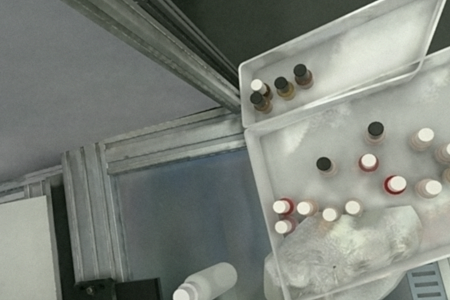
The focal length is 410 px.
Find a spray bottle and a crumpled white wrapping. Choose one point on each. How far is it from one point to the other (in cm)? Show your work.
Spray bottle: at (209, 280), depth ≈ 44.3 cm
Crumpled white wrapping: at (325, 239), depth ≈ 45.3 cm
Gap in the image plane ≈ 13.8 cm
Depth gap = 45.3 - 44.3 = 1.0 cm
Straight-line distance = sqrt(gap in the image plane^2 + depth gap^2) = sqrt(13.8^2 + 1.0^2) = 13.8 cm
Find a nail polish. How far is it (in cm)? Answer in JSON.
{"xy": [286, 93], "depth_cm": 49.3}
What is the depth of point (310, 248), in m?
0.461
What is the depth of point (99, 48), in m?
0.344
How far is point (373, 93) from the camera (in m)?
0.477
